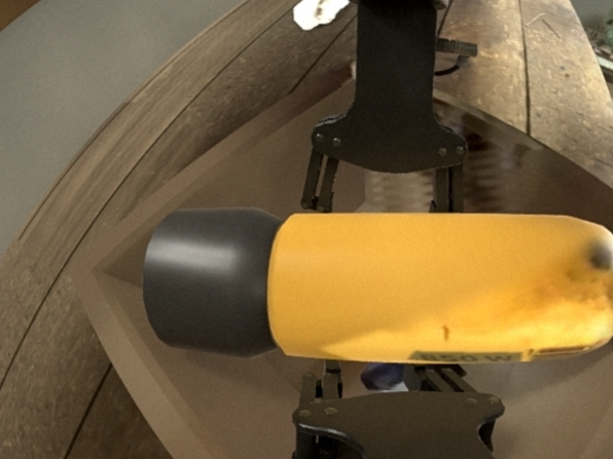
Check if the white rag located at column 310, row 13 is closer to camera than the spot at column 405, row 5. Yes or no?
no

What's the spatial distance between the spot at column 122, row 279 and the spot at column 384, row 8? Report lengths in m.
0.239 meters

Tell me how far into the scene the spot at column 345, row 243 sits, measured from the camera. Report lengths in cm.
15.7 centimeters

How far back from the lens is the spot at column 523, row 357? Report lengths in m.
0.145 meters

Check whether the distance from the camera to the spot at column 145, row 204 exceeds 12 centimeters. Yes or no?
yes

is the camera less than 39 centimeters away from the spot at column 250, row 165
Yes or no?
yes

